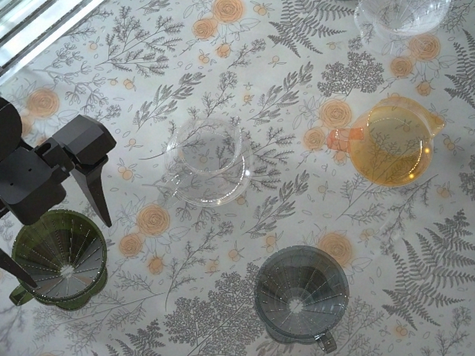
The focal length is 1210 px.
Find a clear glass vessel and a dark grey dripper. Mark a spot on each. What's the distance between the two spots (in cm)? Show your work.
Clear glass vessel: pixel (205, 147), depth ≈ 147.2 cm
Dark grey dripper: pixel (312, 325), depth ≈ 135.8 cm
Offset in the image plane ≈ 23.7 cm
Depth offset = 147.2 − 135.8 = 11.4 cm
Total distance = √(offset in the image plane² + depth offset²) = √(23.7² + 11.4²) = 26.3 cm
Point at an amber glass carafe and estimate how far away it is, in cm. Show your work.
Location: (399, 132)
Opposite edges: (361, 174), (414, 100)
Apparent size = √((414 − 361)² + (174 − 100)²) = 91 px
Physical size ≈ 11.0 cm
Distance from the camera = focal length × physical size ÷ apparent size = 1210 × 11.0 ÷ 91 = 146.3 cm
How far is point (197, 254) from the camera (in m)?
1.436
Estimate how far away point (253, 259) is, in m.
1.436
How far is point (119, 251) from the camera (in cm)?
143.5
